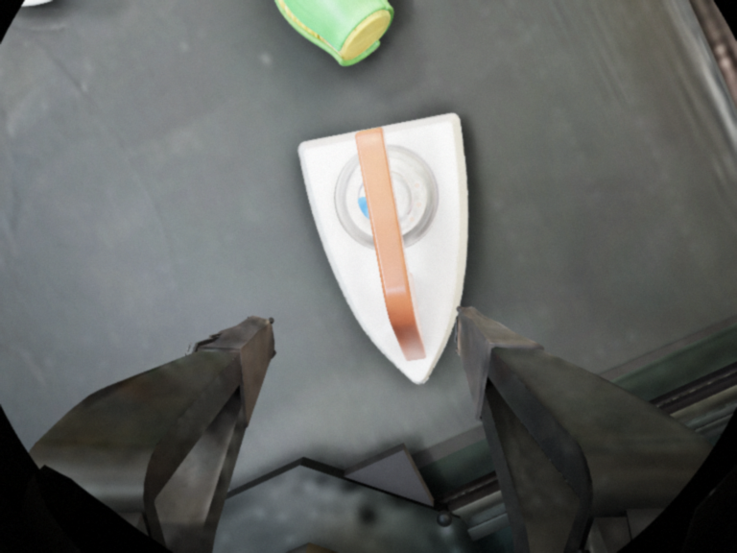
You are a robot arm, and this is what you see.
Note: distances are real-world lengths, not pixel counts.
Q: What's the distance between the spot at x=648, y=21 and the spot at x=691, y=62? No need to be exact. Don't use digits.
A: One inch.
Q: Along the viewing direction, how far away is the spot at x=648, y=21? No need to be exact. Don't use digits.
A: Ten inches.
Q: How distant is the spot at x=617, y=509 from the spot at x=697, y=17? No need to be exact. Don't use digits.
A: Ten inches.
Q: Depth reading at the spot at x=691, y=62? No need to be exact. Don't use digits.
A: Ten inches.
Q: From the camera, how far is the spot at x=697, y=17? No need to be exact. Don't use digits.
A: Ten inches.
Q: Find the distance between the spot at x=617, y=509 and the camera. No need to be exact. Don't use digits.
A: Three inches.
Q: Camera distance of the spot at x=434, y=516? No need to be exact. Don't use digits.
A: Eleven inches.
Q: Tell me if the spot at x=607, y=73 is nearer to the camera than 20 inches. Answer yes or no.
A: Yes.
